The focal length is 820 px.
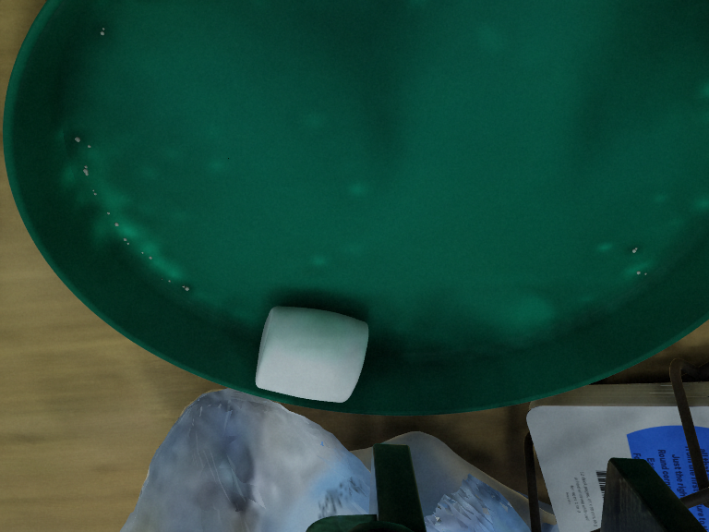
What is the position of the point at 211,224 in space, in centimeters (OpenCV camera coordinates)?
(-3.9, -1.1, 22.8)

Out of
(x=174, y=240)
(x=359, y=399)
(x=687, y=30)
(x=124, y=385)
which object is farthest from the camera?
(x=124, y=385)

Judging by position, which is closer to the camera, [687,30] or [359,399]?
[687,30]

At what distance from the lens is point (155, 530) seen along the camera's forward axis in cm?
27.8

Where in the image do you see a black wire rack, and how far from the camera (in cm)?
(687,368), 27.7 cm

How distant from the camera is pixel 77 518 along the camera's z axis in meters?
0.41

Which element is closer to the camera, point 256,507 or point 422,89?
point 422,89

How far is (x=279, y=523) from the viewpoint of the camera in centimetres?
28.2

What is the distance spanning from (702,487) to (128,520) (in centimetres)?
17.6

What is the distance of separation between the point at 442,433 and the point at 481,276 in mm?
108

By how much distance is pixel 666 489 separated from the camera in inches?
5.79

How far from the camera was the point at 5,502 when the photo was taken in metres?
0.40

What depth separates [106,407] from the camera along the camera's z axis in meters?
0.32

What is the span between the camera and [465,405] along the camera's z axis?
26.7 centimetres

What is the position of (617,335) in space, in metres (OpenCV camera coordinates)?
(0.079, 0.021, 0.246)

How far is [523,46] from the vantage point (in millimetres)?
179

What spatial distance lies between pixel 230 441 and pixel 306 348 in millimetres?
72

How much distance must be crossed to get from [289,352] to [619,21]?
0.417 feet
